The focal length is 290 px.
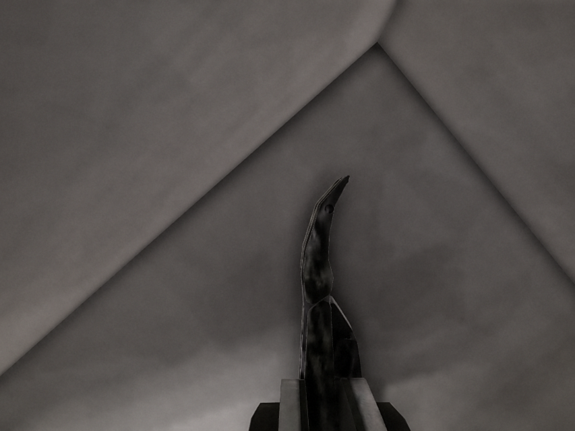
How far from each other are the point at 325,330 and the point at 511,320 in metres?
0.067

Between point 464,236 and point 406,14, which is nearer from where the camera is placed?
point 406,14

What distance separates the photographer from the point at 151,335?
102 mm

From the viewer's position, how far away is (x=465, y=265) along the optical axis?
9.5 cm

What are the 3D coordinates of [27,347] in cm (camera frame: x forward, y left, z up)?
(9.9, 8.8, -4.5)

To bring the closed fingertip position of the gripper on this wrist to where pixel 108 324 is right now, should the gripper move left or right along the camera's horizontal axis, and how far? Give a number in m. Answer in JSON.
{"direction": "left", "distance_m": 0.072}

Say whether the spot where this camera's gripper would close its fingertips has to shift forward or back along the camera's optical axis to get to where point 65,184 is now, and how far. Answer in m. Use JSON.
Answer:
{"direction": "back", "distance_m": 0.045}

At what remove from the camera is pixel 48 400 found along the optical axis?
0.106m

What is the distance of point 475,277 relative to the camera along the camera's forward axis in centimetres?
9.6

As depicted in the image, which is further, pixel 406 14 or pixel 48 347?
pixel 48 347

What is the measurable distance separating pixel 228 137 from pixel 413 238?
0.221 feet

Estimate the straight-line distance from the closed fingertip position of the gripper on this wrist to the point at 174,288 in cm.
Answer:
5.9

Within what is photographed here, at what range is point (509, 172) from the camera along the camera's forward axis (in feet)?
0.269

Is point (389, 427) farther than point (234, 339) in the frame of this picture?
No

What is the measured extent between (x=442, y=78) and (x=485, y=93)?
0.51 inches

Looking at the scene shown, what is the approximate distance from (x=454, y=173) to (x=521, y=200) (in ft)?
0.066

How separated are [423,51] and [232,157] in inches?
2.32

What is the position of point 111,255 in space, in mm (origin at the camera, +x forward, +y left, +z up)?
(78, 47, -11)

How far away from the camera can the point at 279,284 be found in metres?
0.099

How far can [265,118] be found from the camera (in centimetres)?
7.4

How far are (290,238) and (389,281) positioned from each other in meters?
0.036

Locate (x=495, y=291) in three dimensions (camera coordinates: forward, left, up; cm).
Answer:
(9.6, -6.9, -2.5)

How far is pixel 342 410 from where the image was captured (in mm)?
75

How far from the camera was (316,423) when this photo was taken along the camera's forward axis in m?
0.081

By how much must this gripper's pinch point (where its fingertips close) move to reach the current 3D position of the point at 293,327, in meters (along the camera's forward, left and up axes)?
(0.018, 0.007, 0.015)
